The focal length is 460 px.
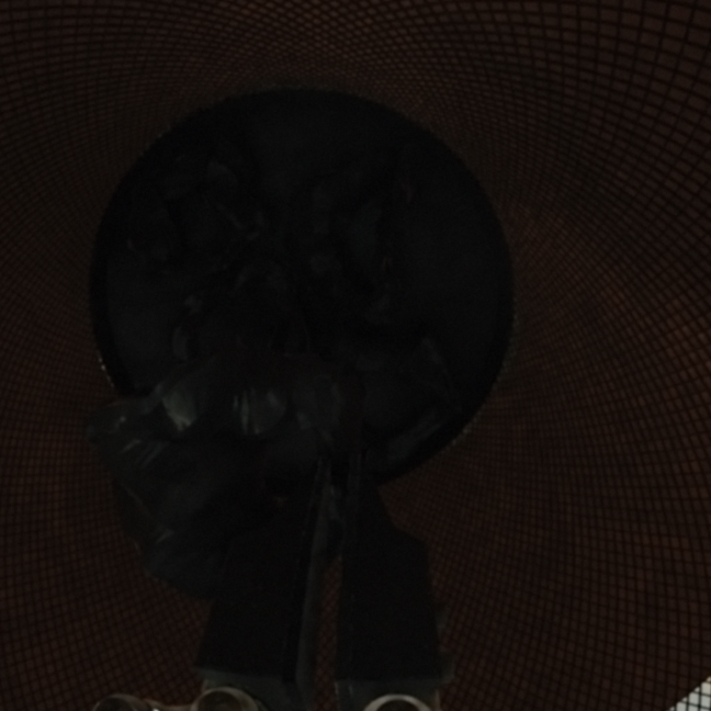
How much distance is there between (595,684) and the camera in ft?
0.299

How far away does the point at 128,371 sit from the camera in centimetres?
19.3

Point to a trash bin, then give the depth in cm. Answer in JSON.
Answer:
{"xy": [87, 4], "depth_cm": 5.5}

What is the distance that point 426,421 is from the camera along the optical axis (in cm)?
20.2

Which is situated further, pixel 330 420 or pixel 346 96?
pixel 346 96

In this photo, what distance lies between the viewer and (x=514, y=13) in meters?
0.055

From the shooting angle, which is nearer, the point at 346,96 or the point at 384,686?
the point at 384,686

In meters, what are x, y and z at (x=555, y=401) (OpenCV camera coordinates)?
(0.069, 0.017, 0.149)

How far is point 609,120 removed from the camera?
6.8 centimetres

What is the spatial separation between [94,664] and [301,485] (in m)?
0.104

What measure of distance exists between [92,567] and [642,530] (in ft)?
0.566

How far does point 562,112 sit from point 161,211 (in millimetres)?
139

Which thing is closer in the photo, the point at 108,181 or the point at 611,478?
the point at 611,478

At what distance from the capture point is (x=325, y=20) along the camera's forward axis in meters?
0.083

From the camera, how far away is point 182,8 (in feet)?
0.220

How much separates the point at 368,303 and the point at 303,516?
10.6 cm

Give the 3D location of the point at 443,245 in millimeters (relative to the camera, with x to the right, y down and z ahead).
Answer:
(36, -44, 178)

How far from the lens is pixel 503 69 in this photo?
0.077 meters
